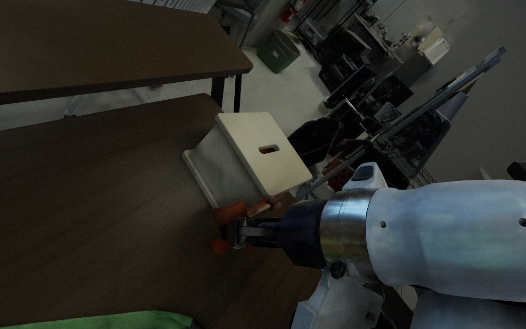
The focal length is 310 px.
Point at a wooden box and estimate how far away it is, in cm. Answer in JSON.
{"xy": [241, 162], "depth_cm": 46.4}
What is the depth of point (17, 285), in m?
0.288
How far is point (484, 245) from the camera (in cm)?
19.9
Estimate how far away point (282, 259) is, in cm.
54.4
